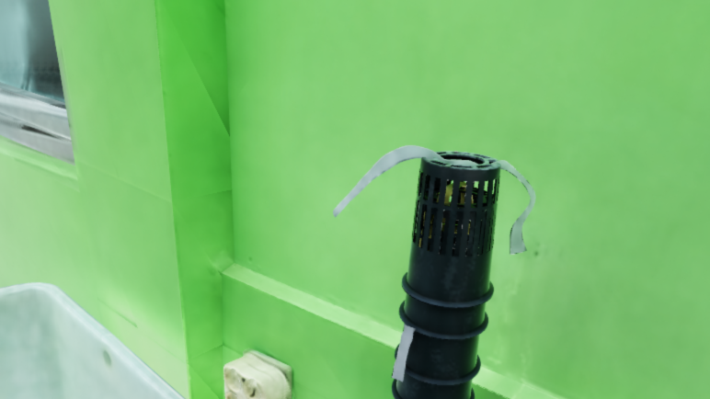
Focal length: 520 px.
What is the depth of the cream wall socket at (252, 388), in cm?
76.1
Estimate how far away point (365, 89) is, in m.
0.561
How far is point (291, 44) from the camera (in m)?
0.596
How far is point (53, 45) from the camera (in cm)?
88.0
